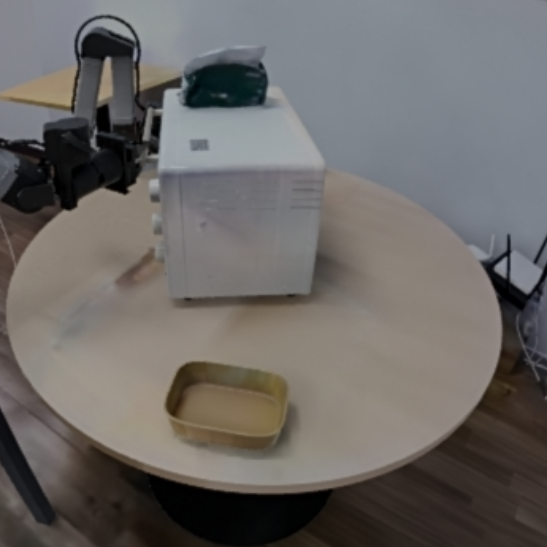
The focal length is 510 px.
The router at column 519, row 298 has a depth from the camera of 158.8 cm.
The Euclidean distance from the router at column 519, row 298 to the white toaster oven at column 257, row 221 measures 117.4 cm.
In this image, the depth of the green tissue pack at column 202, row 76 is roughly 90.0 cm.
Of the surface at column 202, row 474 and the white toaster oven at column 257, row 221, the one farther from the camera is the white toaster oven at column 257, row 221.
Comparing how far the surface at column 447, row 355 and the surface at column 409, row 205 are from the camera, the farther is the surface at column 409, row 205.
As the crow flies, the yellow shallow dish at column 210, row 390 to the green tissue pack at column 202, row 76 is 57.1 cm.
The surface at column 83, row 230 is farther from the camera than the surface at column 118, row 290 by 16.3 cm.
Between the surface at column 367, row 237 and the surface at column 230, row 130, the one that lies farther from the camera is the surface at column 367, row 237.
